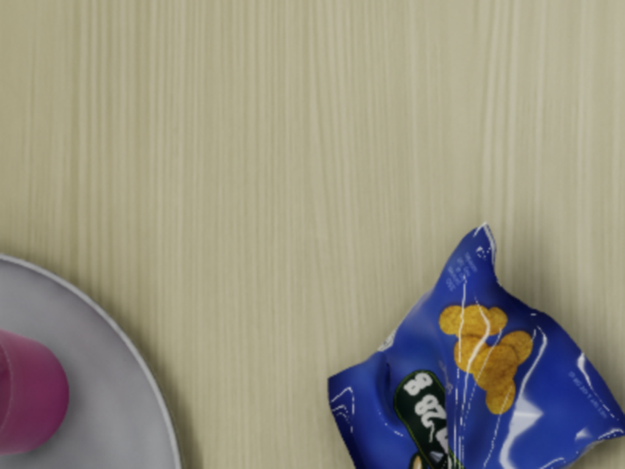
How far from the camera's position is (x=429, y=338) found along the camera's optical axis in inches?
116.77

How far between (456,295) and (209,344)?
0.163 m

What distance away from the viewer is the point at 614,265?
2.965 metres

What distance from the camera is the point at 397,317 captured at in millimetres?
3010

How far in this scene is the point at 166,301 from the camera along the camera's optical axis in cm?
306.2

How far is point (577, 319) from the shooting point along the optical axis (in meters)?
2.971

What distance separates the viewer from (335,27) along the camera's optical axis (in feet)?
9.954

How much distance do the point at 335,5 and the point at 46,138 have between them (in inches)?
6.78

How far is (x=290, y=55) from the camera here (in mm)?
3043

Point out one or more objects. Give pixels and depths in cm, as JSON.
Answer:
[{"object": "blue snack bag", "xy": [437, 454], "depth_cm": 295.5}]

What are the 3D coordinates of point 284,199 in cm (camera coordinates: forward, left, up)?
(303.9, 1.4, 1.7)

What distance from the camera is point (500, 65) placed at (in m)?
2.996

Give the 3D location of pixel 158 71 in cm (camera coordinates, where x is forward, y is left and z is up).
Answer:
(307.2, 7.8, 8.2)
